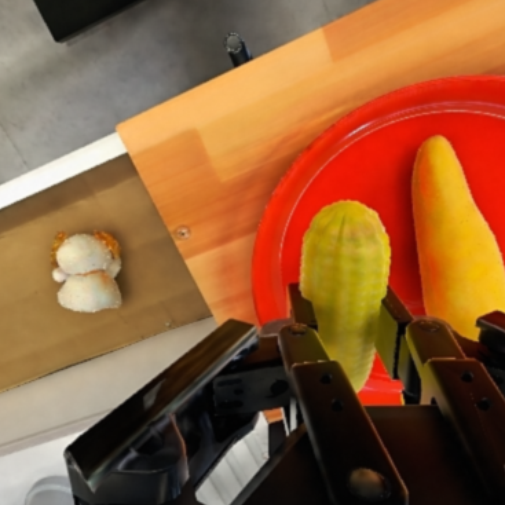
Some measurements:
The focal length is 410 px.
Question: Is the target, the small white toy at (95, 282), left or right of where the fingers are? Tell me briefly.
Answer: That's left.

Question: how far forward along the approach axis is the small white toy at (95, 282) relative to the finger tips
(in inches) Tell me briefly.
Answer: 4.7 inches or so.

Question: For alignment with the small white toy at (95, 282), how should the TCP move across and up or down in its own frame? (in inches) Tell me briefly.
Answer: Go 5.9 inches left and 1.6 inches down.

